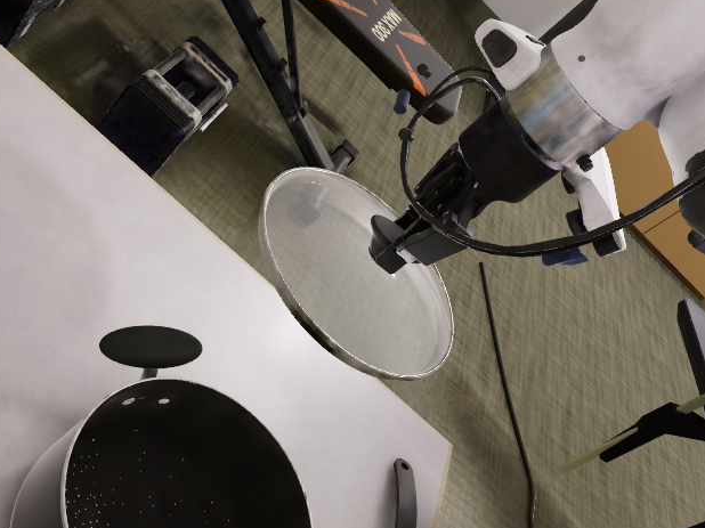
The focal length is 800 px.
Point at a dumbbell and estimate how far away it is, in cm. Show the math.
Pixel: (148, 110)
Edge pixels: (140, 75), (195, 131)
Apparent size = √((195 − 140)² + (131 − 75)²) = 78 px
Real size ≈ 14.5 cm
Distance = focal length × real size / apparent size = 800 × 14.5 / 78 = 148.7 cm
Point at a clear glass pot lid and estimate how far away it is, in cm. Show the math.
Pixel: (326, 251)
Edge pixels: (279, 175), (427, 376)
Apparent size = √((427 − 279)² + (376 − 175)²) = 250 px
Real size ≈ 22.8 cm
Distance = focal length × real size / apparent size = 800 × 22.8 / 250 = 73.0 cm
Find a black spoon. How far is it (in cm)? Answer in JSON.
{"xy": [406, 513], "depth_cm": 89.7}
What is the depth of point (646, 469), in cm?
241.7
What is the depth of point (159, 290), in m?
0.869
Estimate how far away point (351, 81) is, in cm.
250.2
